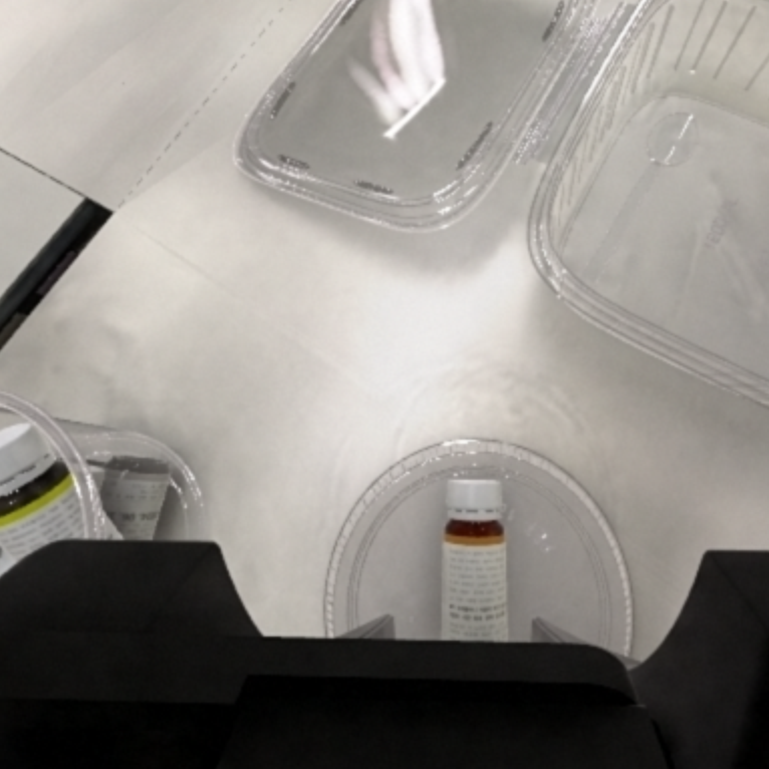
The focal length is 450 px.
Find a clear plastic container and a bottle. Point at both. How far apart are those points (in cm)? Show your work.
Clear plastic container: pixel (767, 268), depth ≈ 21.6 cm
Bottle: pixel (484, 549), depth ≈ 16.3 cm
Difference across the image ≈ 17.8 cm
Depth difference = 21.6 - 16.3 = 5.3 cm
Total distance = √(difference across the image² + depth difference²) = √(17.8² + 5.3²) = 18.6 cm
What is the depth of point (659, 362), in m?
0.206
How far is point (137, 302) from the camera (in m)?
0.222
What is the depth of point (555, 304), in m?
0.215
